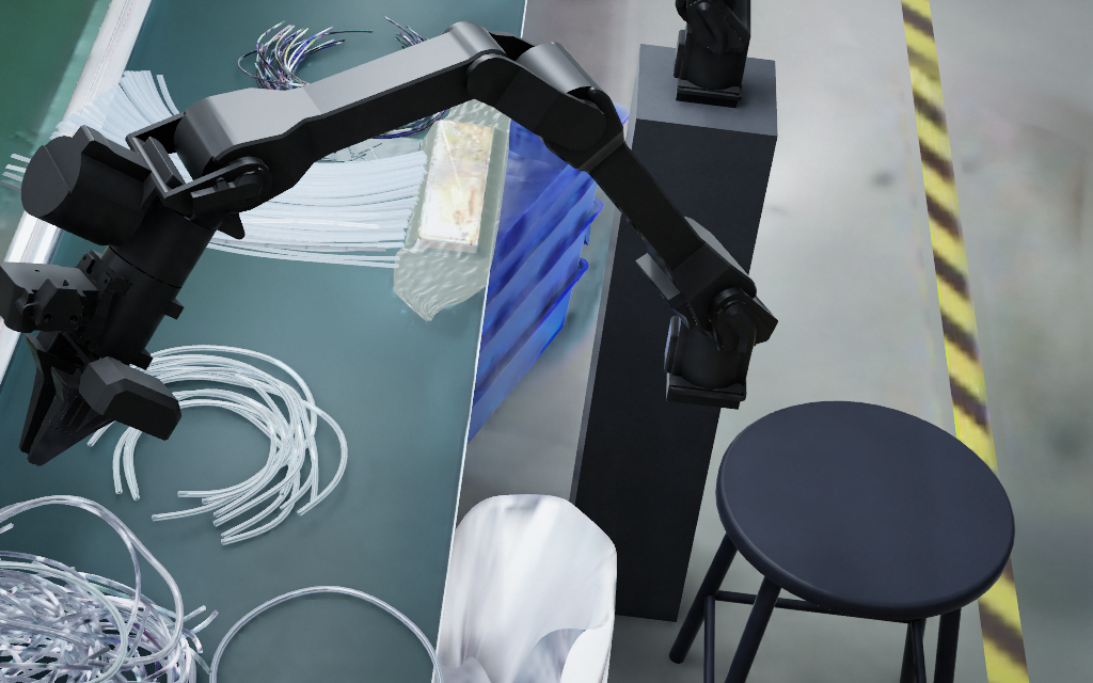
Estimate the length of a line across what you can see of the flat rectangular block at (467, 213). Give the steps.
True size ≈ 7.7 cm
Opposite edges: (416, 202), (499, 220)
Size in the image = √((499 - 416)² + (220 - 202)²) = 85 px
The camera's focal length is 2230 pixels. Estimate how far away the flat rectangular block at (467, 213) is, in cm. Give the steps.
Depth = focal length · true size / size in the image = 2230 · 7.7 / 85 = 202.0 cm
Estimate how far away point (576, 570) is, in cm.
188.9
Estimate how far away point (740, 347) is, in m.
1.801
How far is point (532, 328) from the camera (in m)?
2.861
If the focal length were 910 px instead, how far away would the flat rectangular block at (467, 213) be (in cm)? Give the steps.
Depth = focal length · true size / size in the image = 910 · 7.7 / 85 = 82.4 cm
